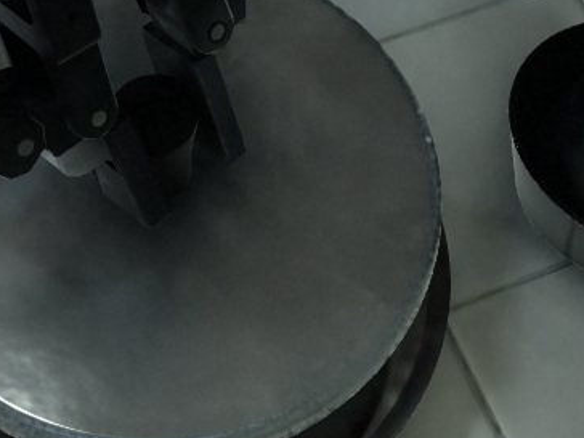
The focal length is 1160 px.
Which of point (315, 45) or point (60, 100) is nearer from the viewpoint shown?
point (60, 100)

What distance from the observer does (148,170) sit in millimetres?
284

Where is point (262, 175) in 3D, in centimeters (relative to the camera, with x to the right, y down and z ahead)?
(-0.8, -1.2, 31.9)

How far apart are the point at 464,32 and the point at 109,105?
23.0cm

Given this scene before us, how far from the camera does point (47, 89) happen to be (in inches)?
10.17

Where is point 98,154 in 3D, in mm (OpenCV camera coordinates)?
(-45, -15, 275)

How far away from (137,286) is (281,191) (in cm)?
4.7

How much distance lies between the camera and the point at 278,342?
0.988 feet

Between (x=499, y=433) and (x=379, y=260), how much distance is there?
10.9cm

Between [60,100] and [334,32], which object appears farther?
[334,32]

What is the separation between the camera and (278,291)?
0.306m

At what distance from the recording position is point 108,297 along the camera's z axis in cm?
30.4

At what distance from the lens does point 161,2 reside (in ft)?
0.910

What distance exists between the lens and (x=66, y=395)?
0.294 m

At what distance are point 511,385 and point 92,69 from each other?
206 millimetres

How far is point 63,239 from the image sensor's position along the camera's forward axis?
310mm

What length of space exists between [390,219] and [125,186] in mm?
75

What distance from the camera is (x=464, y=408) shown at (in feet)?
1.287

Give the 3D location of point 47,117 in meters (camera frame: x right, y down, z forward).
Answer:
(-0.053, -0.022, 0.259)

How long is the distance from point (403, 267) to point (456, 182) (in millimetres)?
124
